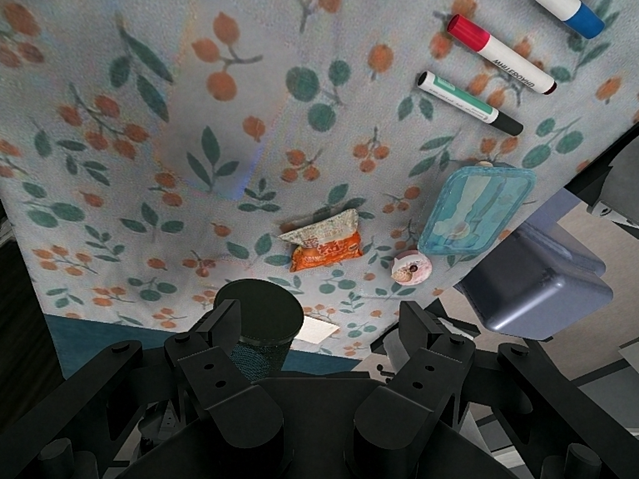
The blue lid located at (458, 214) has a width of fourteen centimetres.
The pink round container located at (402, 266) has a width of seven centimetres.
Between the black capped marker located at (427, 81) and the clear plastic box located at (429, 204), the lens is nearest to the black capped marker.
